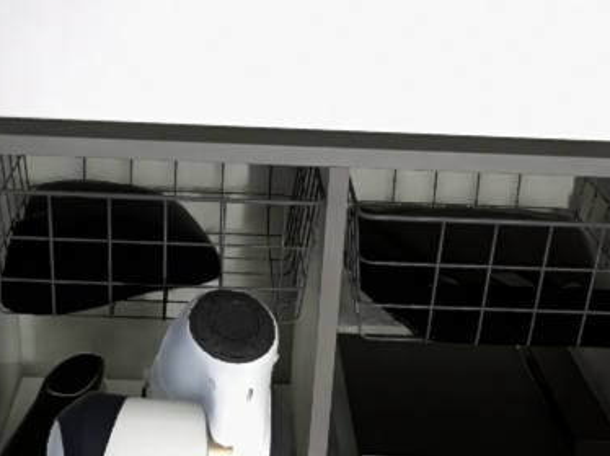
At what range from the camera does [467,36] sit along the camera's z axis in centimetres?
66.7

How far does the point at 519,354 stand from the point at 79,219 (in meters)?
0.566

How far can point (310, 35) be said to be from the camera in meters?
0.661

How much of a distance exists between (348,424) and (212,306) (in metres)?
0.427

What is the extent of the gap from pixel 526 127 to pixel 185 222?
59.1 centimetres

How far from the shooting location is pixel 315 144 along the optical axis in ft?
3.391

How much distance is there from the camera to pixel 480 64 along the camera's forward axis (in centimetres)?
67.4

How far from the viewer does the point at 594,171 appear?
3.443 feet

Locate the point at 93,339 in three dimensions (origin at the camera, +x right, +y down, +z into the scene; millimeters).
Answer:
(-269, 142, 1416)

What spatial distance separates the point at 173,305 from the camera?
1405mm

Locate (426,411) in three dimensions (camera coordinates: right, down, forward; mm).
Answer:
(134, 202, 1235)

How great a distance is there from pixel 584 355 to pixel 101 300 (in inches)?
23.42

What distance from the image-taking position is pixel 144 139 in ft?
3.335

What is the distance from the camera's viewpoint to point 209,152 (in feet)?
3.350

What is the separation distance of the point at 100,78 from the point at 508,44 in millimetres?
241

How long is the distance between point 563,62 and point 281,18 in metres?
0.170

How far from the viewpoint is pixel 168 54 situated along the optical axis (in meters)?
0.661

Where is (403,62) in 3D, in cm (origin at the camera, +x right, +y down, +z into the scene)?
(5.8, -9.8, 67.1)
